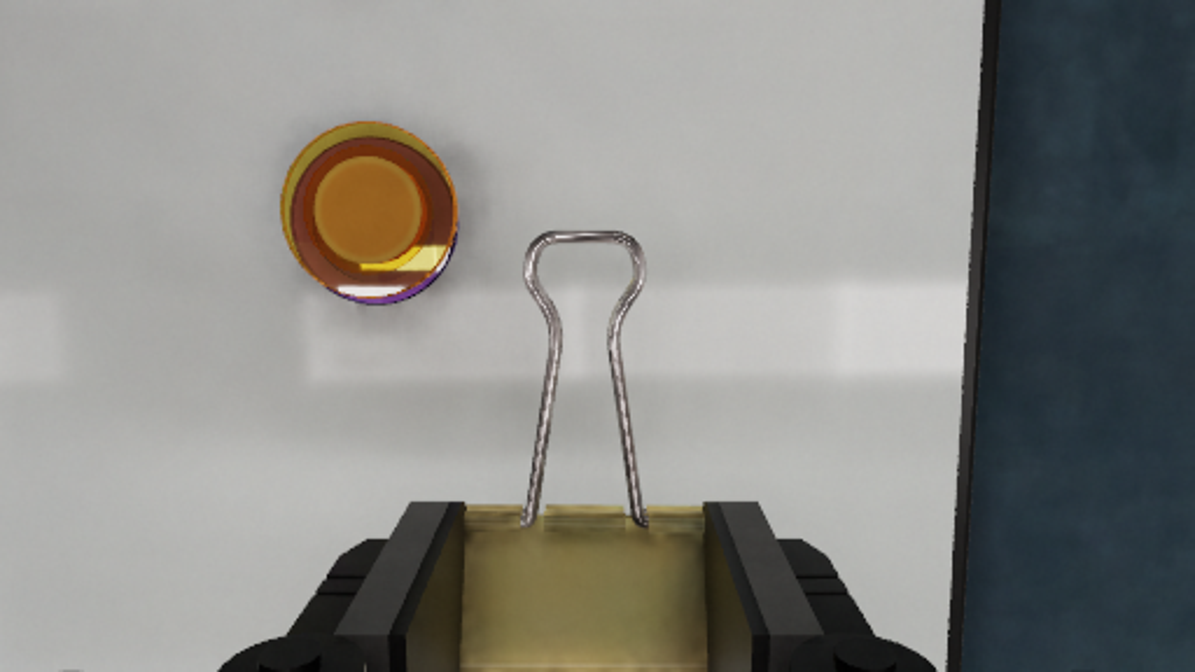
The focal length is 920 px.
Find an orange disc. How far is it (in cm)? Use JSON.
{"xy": [397, 215], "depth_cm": 15.6}
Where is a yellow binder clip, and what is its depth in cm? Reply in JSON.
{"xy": [556, 589], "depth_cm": 11.7}
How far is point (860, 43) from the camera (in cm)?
16.4
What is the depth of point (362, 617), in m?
0.09
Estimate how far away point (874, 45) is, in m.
0.16
